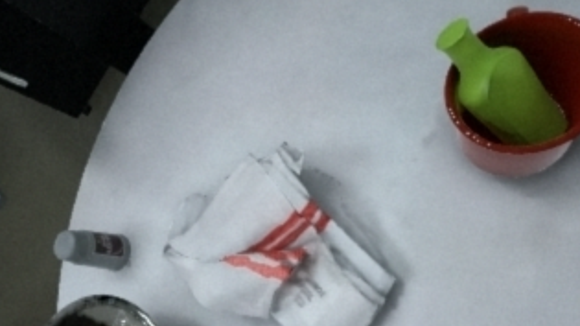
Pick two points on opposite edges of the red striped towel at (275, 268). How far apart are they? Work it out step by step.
Physical size ≈ 12.7 cm
Endpoints: (216, 311), (338, 224)
Size in pixels = √((338 - 216)² + (311 - 224)²) = 150 px
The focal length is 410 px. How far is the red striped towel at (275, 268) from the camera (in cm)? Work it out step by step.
Depth = focal length × physical size / size in pixels = 410 × 12.7 / 150 = 34.7 cm
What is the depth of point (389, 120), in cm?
36.9
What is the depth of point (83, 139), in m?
1.633
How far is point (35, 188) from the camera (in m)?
1.705
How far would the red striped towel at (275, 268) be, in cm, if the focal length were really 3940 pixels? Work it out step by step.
Depth = focal length × physical size / size in pixels = 3940 × 12.7 / 150 = 333.6 cm
